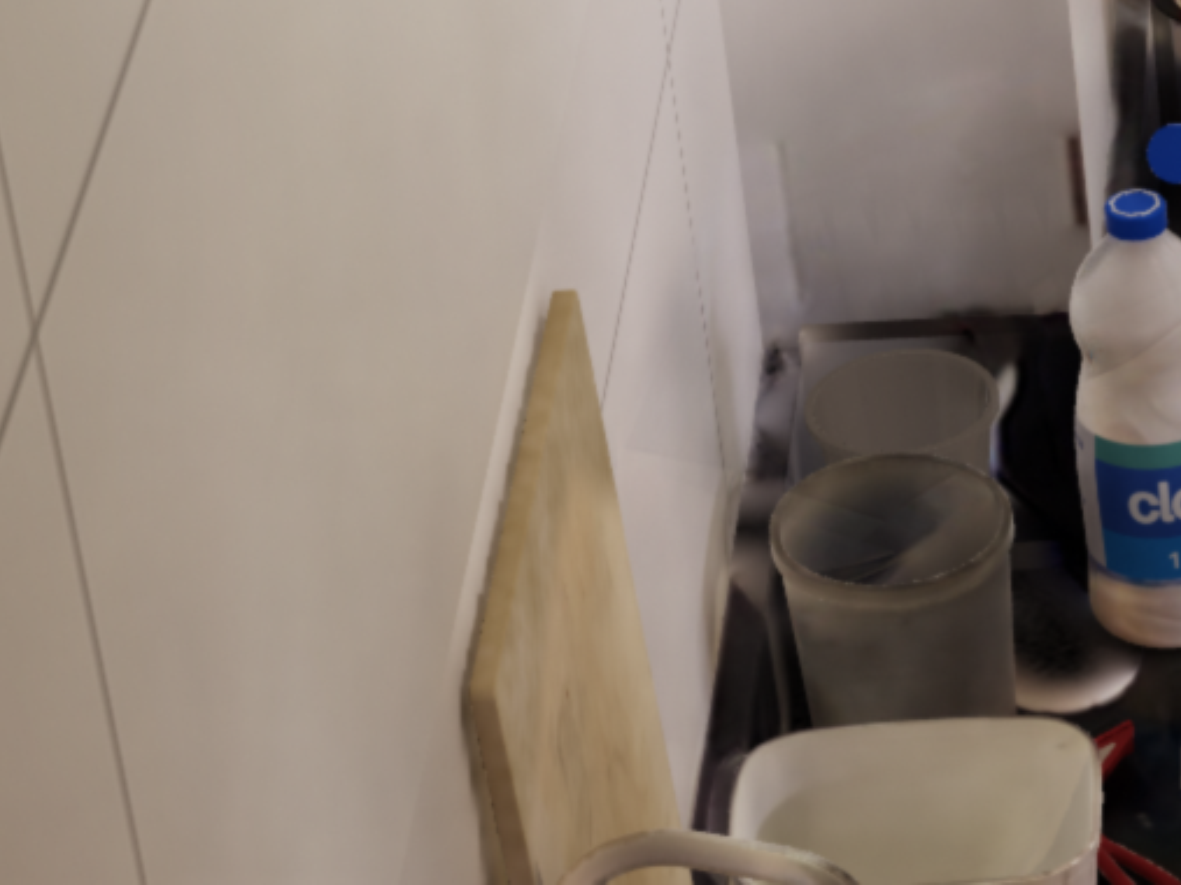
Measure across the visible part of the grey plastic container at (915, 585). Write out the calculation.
Real size: about 10.8 cm
Edges: (787, 593), (1010, 580)
Apparent size = sqrt((1010 - 787)^2 + (593 - 580)^2) = 223 px
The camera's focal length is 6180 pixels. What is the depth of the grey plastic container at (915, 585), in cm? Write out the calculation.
Distance = focal length * real size / apparent size = 6180 * 10.8 / 223 = 299.3 cm
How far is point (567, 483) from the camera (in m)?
2.49
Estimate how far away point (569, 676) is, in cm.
246.0
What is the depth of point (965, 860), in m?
2.96
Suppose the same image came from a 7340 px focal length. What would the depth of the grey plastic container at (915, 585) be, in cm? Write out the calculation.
Distance = focal length * real size / apparent size = 7340 * 10.8 / 223 = 355.5 cm
